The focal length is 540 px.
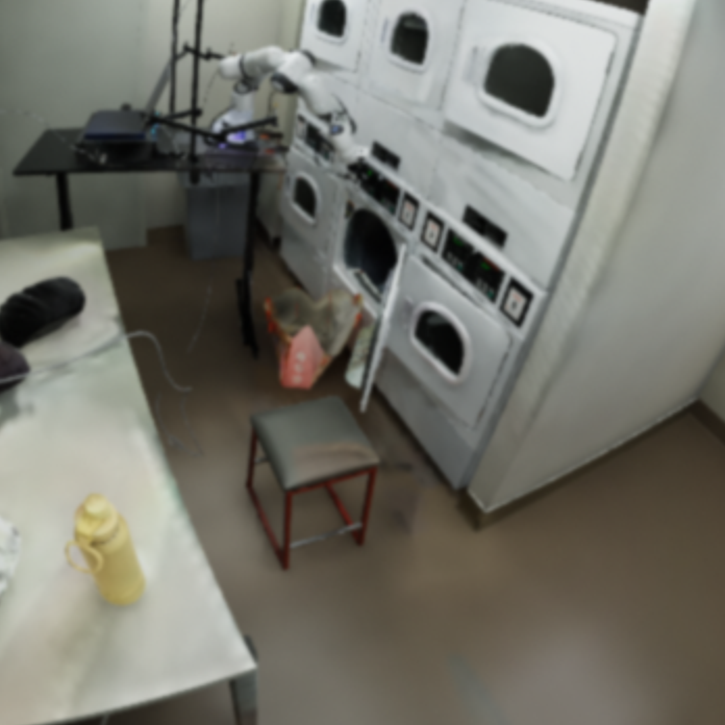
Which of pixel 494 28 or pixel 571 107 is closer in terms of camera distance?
pixel 571 107

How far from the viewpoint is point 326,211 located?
2.82m

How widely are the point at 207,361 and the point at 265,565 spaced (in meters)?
1.22

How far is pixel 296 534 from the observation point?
207.6 cm

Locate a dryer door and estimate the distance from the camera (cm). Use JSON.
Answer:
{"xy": [444, 344], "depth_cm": 209.9}

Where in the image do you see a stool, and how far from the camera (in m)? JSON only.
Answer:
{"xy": [338, 446], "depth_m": 1.789}

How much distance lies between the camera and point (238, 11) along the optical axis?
2798mm

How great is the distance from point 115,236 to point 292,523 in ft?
7.98

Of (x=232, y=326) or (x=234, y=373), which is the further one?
(x=232, y=326)

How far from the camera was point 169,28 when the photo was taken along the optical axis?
2.67m

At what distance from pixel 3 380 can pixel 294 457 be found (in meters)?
0.93

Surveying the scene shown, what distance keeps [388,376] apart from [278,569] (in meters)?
1.07

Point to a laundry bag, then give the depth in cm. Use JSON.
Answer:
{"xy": [296, 369], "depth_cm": 270.2}

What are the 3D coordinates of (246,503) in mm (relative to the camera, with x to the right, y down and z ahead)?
(-473, 583, 2147)

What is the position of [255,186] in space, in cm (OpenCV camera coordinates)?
(-52.1, -84.6, 248.0)

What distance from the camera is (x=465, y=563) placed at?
208.2 centimetres

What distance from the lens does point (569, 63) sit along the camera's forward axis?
1.31 m

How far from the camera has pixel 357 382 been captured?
2071mm

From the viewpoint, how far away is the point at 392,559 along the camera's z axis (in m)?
2.06

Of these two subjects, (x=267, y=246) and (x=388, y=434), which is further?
(x=267, y=246)
